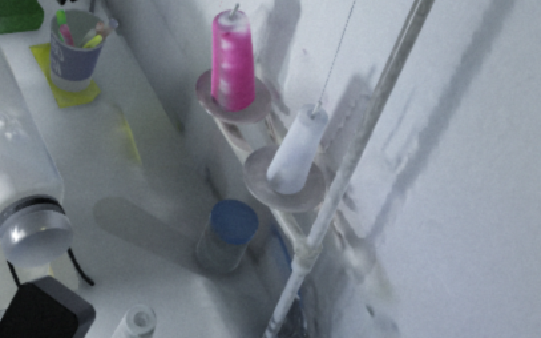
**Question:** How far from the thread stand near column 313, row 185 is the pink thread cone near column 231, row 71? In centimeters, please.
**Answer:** 16.1

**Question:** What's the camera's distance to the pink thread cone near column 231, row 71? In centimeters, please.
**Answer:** 97.1

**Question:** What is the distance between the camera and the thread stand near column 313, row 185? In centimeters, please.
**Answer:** 97.1

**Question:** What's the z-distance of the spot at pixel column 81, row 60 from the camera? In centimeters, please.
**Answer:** 120.6

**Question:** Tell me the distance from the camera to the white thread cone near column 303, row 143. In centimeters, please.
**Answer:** 89.2

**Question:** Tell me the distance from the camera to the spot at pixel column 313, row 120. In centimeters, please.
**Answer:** 87.9

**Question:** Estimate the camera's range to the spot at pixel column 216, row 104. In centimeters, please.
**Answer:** 101.4

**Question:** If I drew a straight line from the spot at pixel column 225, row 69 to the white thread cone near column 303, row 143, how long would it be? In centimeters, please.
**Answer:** 14.6

